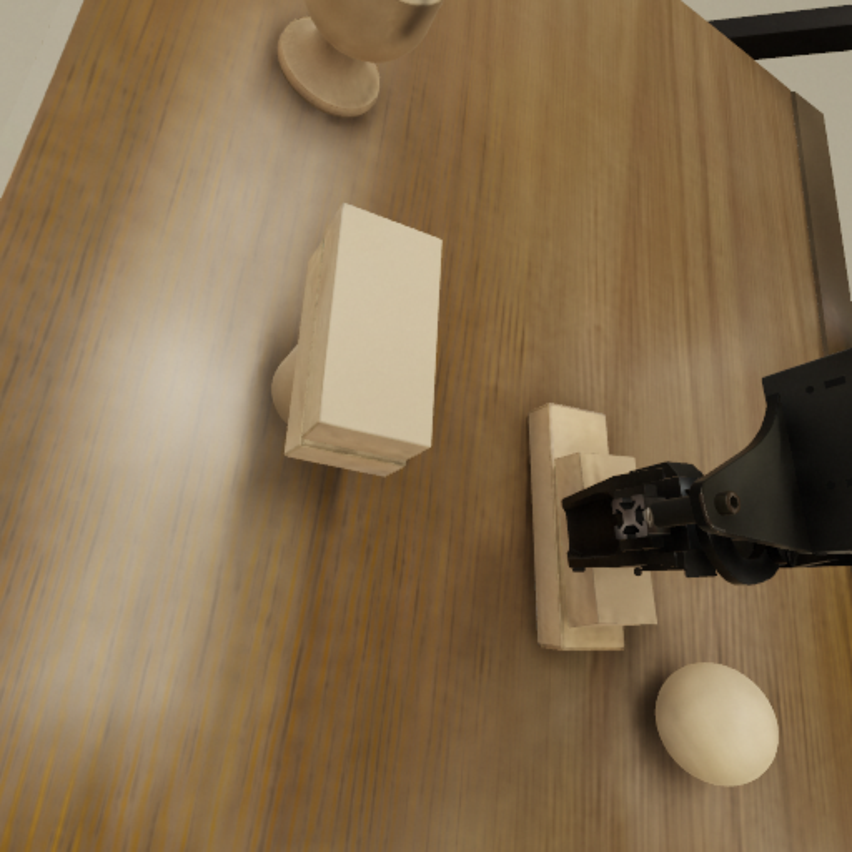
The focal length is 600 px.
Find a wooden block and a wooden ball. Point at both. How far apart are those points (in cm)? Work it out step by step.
Wooden block: at (370, 262), depth ~ 15.5 cm
Wooden ball: at (733, 734), depth ~ 20.7 cm
Gap across the image ~ 19.0 cm
Depth gap = 20.7 - 15.5 = 5.2 cm
Straight-line distance = sqrt(gap across the image**2 + depth gap**2) = sqrt(19.0**2 + 5.2**2) = 19.7 cm
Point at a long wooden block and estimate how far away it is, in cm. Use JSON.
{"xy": [581, 431], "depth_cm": 23.9}
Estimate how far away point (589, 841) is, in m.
0.212
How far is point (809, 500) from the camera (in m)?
0.146
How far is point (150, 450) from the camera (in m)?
0.174
